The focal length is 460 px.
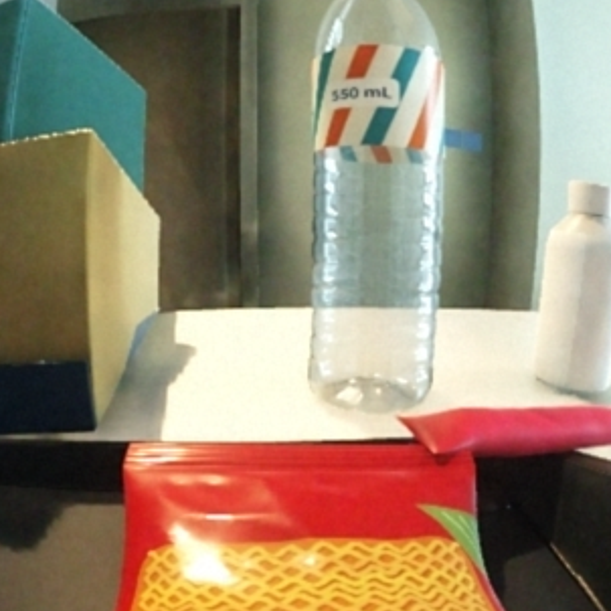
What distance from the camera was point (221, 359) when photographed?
11.98 inches

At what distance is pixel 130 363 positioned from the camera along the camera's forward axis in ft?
0.964

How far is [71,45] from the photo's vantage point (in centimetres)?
24.6

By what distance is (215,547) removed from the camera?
82 mm

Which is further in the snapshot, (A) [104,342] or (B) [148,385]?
(B) [148,385]

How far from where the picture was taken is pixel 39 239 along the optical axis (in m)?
0.183

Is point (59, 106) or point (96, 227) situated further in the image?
point (59, 106)

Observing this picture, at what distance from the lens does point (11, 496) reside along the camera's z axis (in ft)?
0.430

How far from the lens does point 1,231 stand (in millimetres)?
179

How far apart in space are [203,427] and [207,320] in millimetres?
224

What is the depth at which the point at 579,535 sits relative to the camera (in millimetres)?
108

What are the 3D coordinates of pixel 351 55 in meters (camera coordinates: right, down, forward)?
(0.021, -0.112, 0.186)

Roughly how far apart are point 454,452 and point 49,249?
181 mm

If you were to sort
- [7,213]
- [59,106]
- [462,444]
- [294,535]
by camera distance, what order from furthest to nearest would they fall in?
[59,106], [7,213], [462,444], [294,535]

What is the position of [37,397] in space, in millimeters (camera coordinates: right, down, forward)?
(-123, 39, 185)

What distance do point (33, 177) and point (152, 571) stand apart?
0.178 meters

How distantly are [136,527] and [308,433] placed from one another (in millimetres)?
118
